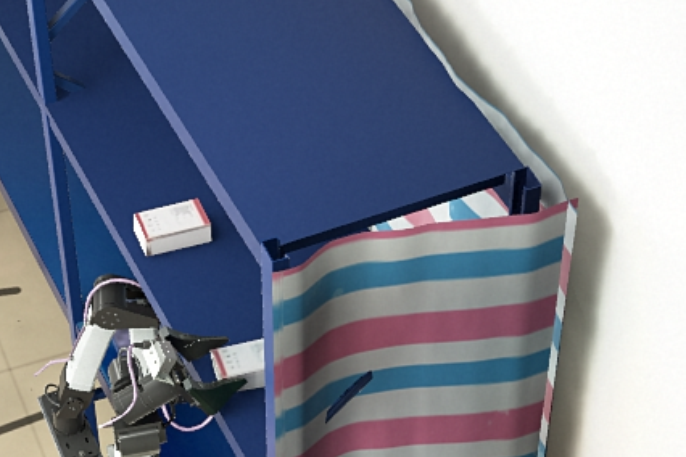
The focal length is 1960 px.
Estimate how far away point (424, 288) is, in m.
2.84
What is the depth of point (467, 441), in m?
3.09
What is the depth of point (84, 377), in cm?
390.7
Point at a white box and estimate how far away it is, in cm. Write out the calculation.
Pixel: (166, 221)
Endpoints: (137, 236), (208, 218)
Span in the image = sqrt((208 - 137)^2 + (236 - 218)^2) = 73 px
Physical span ≈ 13.0 cm
Depth = focal length * physical span / span in the image = 1960 * 13.0 / 73 = 349.0 cm
